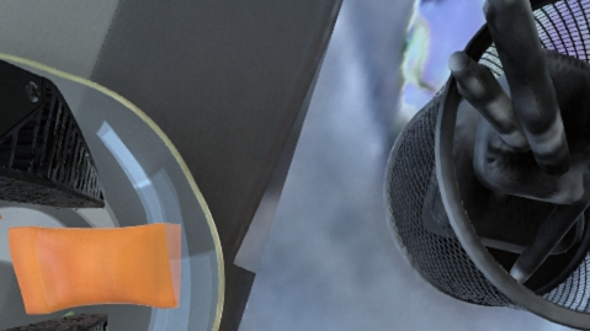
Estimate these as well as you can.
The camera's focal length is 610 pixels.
Straight-line range from the fingertips to the black mesh pen holder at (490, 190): 13 cm.
The fingertips will meet the spot at (461, 108) after a gripper-frame move of 12 cm right, 5 cm up and 2 cm forward.
